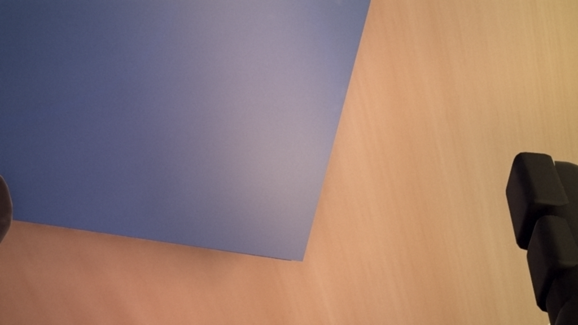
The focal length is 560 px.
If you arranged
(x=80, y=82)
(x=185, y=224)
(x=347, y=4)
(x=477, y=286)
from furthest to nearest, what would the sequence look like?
1. (x=477, y=286)
2. (x=347, y=4)
3. (x=185, y=224)
4. (x=80, y=82)

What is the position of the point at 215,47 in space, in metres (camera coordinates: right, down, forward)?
(-0.025, -0.039, 0.188)

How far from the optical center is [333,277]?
0.931 ft

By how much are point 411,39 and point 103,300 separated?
0.640ft

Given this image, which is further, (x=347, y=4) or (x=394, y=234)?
(x=394, y=234)

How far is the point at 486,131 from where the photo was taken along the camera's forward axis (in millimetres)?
333

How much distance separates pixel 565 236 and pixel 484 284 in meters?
0.266

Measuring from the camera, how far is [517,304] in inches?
14.72

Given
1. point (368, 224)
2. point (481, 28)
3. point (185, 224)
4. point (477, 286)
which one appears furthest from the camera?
point (477, 286)

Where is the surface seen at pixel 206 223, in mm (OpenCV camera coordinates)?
(-29, 21, 195)

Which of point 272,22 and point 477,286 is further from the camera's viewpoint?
point 477,286

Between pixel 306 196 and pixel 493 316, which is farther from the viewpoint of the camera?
pixel 493 316

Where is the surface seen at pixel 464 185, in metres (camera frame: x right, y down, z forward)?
(0.103, 0.014, 0.328)

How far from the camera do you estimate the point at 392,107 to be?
0.290 metres

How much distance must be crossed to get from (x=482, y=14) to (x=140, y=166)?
22.6 centimetres

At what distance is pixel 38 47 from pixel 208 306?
0.136m

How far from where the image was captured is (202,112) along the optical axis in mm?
189

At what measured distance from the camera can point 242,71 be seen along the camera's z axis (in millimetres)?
195

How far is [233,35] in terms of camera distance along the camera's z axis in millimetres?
191

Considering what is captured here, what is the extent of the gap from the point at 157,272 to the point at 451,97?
7.34 inches

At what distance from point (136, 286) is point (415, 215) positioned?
158mm

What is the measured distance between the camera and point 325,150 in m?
0.219

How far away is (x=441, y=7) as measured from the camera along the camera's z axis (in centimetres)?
29.9
